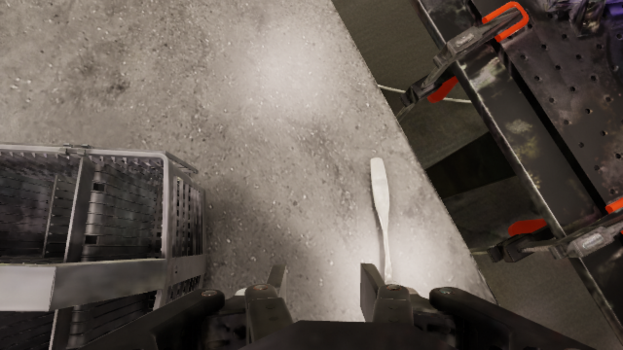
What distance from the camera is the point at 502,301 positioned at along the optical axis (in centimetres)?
127.4

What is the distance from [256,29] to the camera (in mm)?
385

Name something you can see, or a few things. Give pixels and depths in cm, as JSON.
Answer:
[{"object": "silver spoon", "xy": [380, 193], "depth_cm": 34.7}]

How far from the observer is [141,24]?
0.382 metres

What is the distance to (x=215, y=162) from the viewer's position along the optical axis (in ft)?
1.172

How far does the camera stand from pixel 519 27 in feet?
1.205

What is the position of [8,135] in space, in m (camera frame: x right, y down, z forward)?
(-0.289, -0.038, 0.356)

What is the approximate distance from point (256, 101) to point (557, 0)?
310 millimetres

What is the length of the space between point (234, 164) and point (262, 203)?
0.047 m

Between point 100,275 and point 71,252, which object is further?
point 71,252

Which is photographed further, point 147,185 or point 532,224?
point 532,224

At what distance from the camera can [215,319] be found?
0.434ft

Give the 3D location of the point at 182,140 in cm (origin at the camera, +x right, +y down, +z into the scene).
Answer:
(-12.5, -3.3, 36.0)

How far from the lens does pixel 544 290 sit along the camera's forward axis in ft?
4.220

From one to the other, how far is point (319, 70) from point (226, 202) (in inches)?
6.36

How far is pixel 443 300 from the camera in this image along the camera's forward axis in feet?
0.430

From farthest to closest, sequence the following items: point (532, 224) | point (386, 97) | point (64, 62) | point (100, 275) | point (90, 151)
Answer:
1. point (386, 97)
2. point (532, 224)
3. point (64, 62)
4. point (90, 151)
5. point (100, 275)
